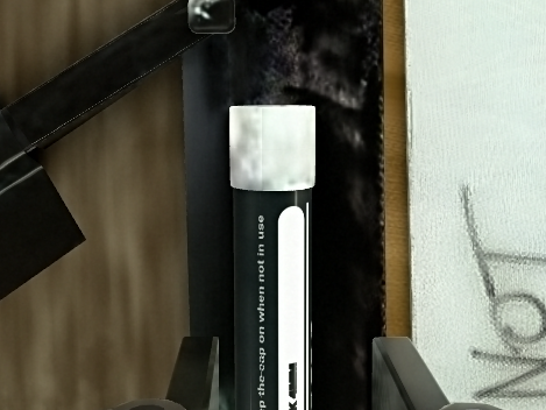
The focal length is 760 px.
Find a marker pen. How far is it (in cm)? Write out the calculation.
Location: (261, 210)
Edges: (234, 309), (311, 309)
Size in the image = 311 - 234 = 77 px
Actual size ~ 1.6 cm
Depth = focal length * actual size / size in the image = 760 * 1.6 / 77 = 15.8 cm
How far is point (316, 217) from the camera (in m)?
0.17
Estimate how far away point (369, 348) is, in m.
0.17
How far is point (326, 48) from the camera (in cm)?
16.6
